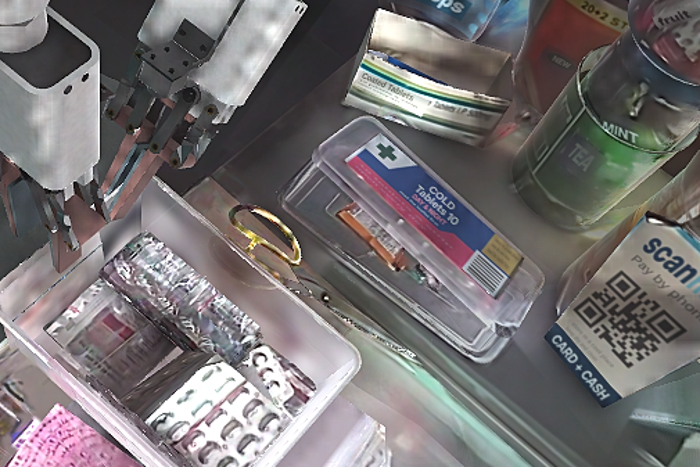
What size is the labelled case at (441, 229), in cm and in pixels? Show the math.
Actual span ≈ 23.7 cm
Opposite edges: (337, 131), (527, 310)
Span in pixels = √((527 − 337)² + (310 − 131)²) = 261 px
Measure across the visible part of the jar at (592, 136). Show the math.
Actual span ≈ 10.6 cm
Opposite edges: (556, 98), (638, 185)
Span in pixels = √((638 − 556)² + (185 − 98)²) = 120 px
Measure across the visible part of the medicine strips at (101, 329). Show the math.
Actual span ≈ 8.5 cm
Opposite edges: (72, 302), (148, 374)
Span in pixels = √((148 − 72)² + (374 − 302)²) = 105 px
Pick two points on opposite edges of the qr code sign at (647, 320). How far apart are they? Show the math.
Actual span ≈ 9.9 cm
Opposite edges: (593, 276), (695, 360)
Span in pixels = √((695 − 593)² + (360 − 276)²) = 132 px
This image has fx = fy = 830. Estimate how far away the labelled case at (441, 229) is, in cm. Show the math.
Depth = focal length × actual span / span in pixels = 830 × 23.7 / 261 = 75.4 cm
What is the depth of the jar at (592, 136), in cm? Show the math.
Depth = focal length × actual span / span in pixels = 830 × 10.6 / 120 = 73.3 cm
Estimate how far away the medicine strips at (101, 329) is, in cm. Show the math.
Depth = focal length × actual span / span in pixels = 830 × 8.5 / 105 = 67.2 cm
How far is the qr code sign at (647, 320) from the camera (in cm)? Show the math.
Depth = focal length × actual span / span in pixels = 830 × 9.9 / 132 = 62.2 cm
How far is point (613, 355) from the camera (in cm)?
69.9
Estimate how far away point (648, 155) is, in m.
0.70
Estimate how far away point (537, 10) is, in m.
0.79
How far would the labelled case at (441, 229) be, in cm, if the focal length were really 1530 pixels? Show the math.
Depth = focal length × actual span / span in pixels = 1530 × 23.7 / 261 = 138.9 cm
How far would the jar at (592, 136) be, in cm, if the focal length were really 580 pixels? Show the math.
Depth = focal length × actual span / span in pixels = 580 × 10.6 / 120 = 51.2 cm
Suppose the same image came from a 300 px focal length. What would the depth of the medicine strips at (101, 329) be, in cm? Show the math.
Depth = focal length × actual span / span in pixels = 300 × 8.5 / 105 = 24.3 cm
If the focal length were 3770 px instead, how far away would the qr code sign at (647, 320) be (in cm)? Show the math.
Depth = focal length × actual span / span in pixels = 3770 × 9.9 / 132 = 282.8 cm
